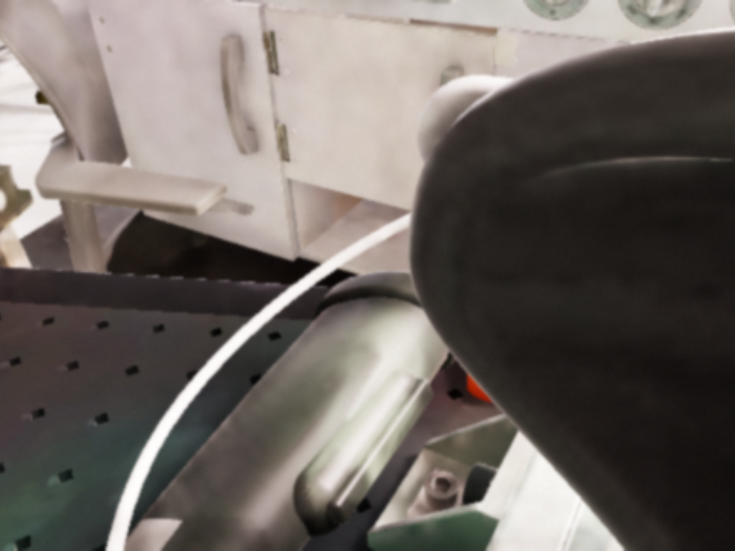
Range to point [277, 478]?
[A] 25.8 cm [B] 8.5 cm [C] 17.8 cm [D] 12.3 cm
[C] 17.8 cm
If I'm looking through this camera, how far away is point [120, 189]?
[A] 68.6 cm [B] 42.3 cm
[A] 68.6 cm
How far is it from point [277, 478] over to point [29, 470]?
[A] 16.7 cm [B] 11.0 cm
[B] 11.0 cm
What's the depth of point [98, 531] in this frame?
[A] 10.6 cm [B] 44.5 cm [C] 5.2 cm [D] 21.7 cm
[D] 21.7 cm
